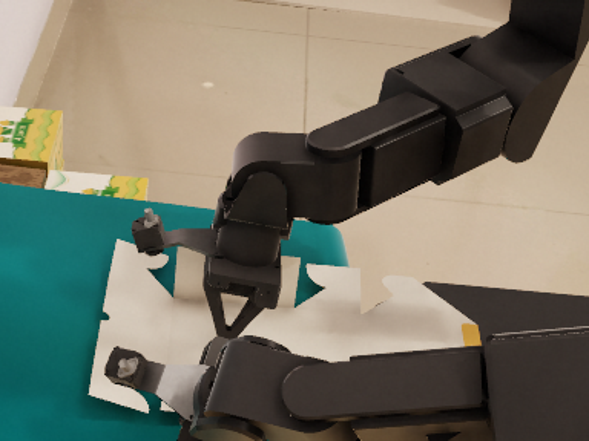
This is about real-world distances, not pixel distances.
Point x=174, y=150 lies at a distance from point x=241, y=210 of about 1.2 m.
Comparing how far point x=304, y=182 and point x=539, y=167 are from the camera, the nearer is point x=304, y=182.
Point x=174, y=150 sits 2.7 m from the camera.
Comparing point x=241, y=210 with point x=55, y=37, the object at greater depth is point x=55, y=37.
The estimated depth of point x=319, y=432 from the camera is 1.2 m.
